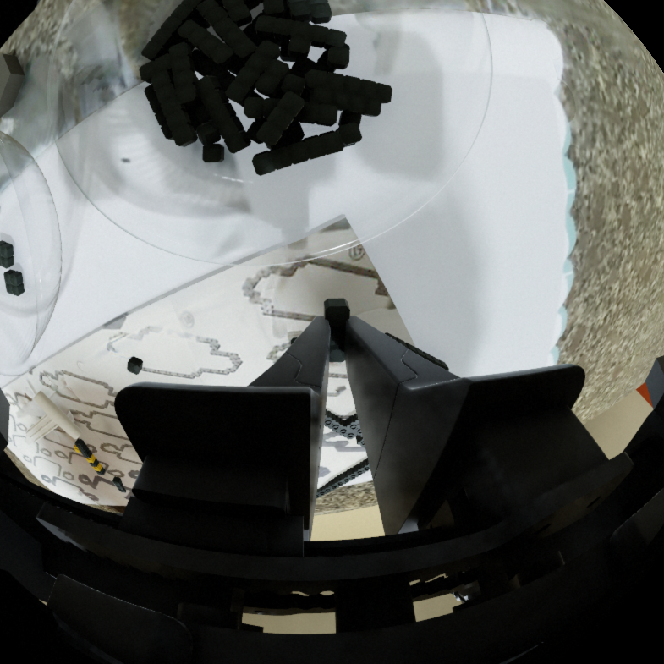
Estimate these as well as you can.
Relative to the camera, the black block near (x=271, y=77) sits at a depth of 3 in.
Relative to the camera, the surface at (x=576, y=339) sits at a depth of 8 in.
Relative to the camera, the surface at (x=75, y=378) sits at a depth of 7 in.
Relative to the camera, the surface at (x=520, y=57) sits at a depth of 4 in.
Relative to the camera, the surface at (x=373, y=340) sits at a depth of 3 in.
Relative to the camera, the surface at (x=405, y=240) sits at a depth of 6 in.
